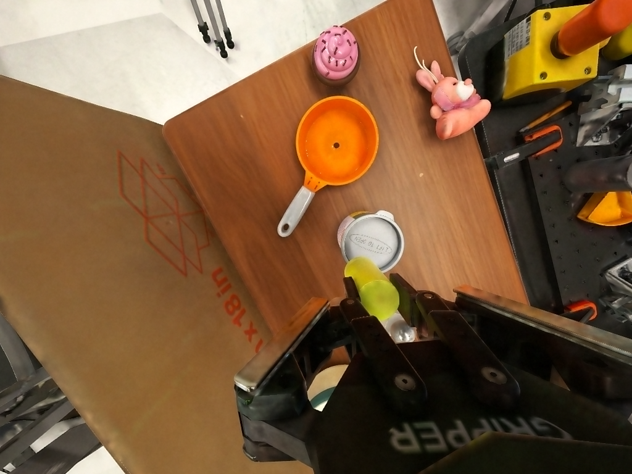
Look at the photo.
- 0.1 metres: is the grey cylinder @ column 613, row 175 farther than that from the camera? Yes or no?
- Yes
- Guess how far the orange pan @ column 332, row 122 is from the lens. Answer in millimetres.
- 249 millimetres
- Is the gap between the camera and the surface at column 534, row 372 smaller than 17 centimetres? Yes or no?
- Yes
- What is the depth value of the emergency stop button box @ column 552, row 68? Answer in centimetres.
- 23.5 centimetres
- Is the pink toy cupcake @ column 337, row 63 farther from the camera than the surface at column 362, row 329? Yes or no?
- Yes
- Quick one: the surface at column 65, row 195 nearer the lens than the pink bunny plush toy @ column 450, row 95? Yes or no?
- Yes
